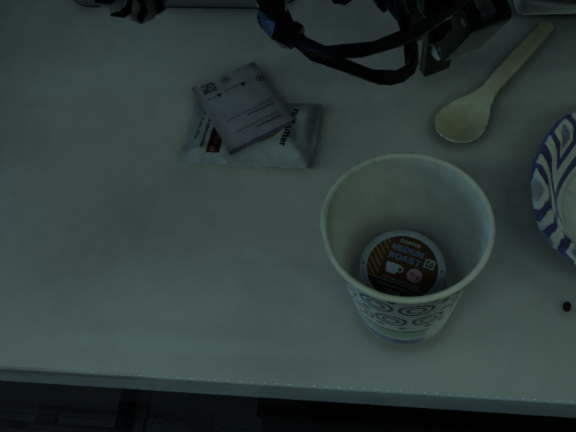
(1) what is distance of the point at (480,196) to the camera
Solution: 12.6 inches.
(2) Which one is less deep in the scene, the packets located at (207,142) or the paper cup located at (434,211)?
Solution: The paper cup.
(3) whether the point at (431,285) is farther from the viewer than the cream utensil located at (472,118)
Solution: No.
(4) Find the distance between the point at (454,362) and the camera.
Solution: 15.6 inches.
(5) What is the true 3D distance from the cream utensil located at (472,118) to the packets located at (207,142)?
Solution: 8.2 inches.
